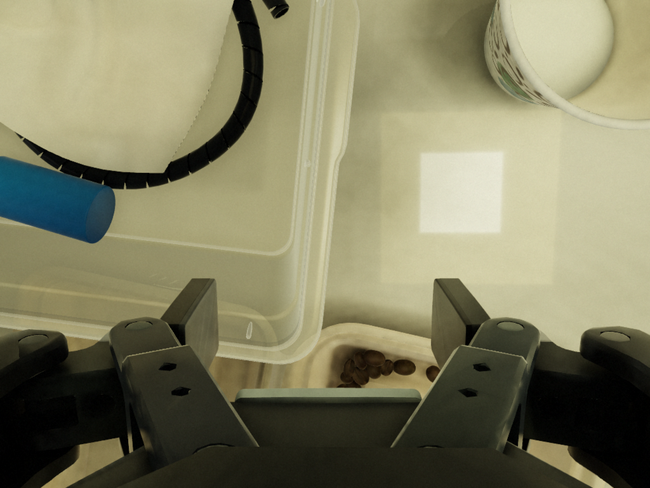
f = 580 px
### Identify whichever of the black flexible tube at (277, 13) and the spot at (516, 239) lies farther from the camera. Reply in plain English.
I think the spot at (516, 239).

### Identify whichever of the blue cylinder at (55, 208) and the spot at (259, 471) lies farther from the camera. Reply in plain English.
I think the blue cylinder at (55, 208).

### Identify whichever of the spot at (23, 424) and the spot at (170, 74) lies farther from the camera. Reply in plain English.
I think the spot at (170, 74).

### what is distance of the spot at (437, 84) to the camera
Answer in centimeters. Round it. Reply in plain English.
The spot at (437, 84) sits about 30 centimeters away.

